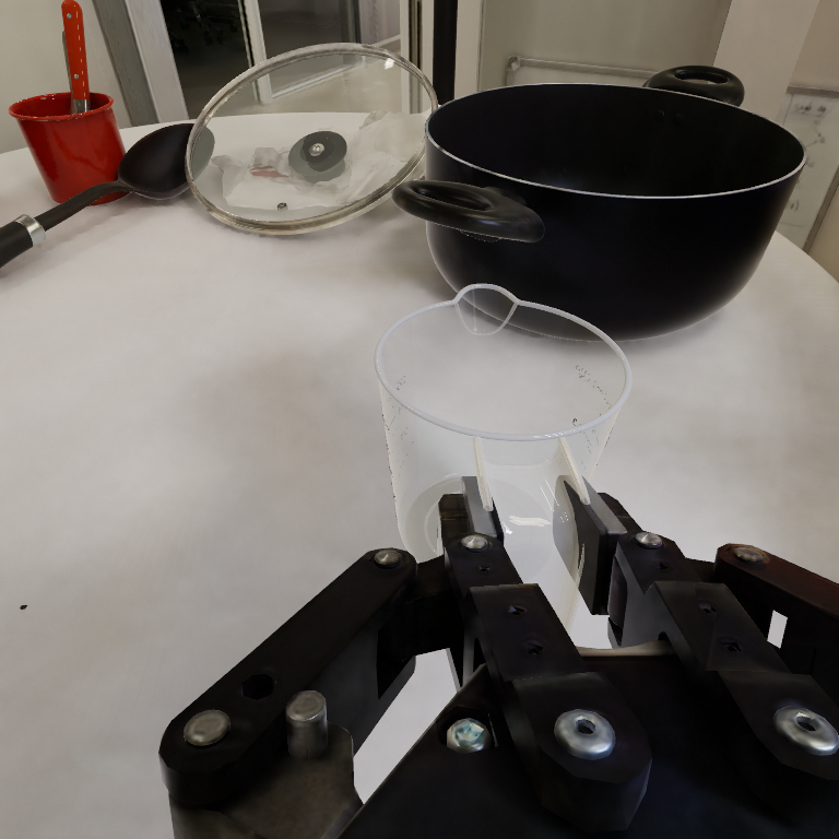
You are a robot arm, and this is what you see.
Does the extended centerline of the gripper come within 2 in of the black cooking pot @ (557,208)? No
